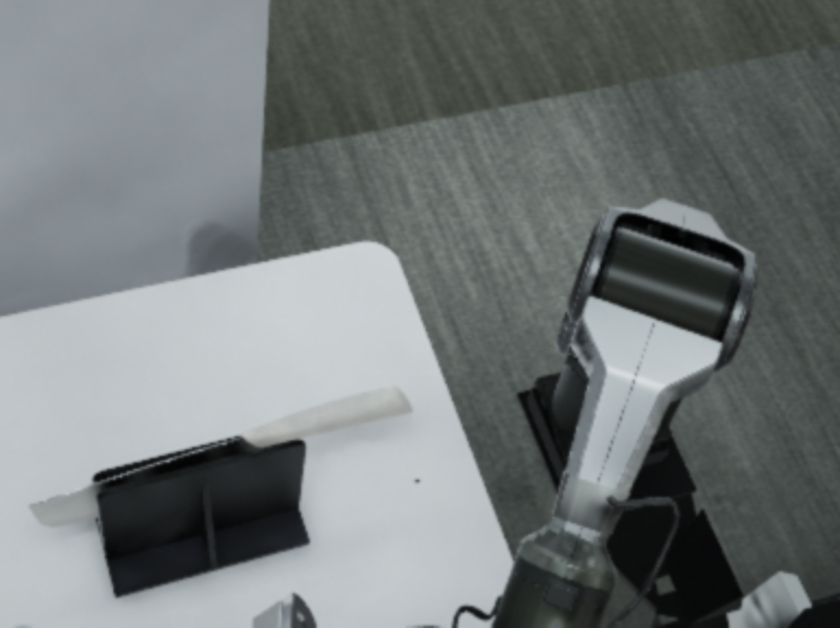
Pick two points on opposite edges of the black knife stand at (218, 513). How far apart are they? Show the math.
Real size: about 15.9 cm
Edge pixels: (102, 545), (300, 492)
Size in pixels = sqrt((300 - 102)^2 + (545 - 492)^2) = 205 px
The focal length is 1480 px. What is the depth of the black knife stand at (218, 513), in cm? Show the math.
Depth = focal length * real size / size in pixels = 1480 * 15.9 / 205 = 114.8 cm
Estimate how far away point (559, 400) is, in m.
1.20
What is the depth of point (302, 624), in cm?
81.6
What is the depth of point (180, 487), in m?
1.09
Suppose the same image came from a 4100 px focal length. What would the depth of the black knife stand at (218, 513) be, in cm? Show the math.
Depth = focal length * real size / size in pixels = 4100 * 15.9 / 205 = 318.0 cm
